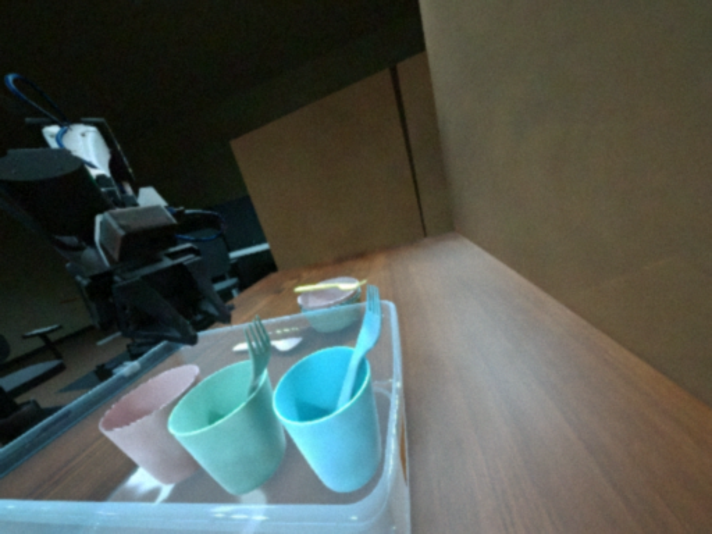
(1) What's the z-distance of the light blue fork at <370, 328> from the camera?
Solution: Approx. 19 centimetres
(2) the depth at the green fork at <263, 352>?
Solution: Approx. 17 centimetres
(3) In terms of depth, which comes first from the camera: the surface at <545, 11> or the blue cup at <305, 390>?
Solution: The blue cup at <305, 390>
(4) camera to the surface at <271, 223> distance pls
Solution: Approx. 101 centimetres
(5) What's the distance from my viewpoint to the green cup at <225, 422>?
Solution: Approx. 17 centimetres
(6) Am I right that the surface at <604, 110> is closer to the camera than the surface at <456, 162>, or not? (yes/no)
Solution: Yes
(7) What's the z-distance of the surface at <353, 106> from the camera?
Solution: Approx. 83 centimetres
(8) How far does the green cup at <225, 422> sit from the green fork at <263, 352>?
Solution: Approx. 5 centimetres
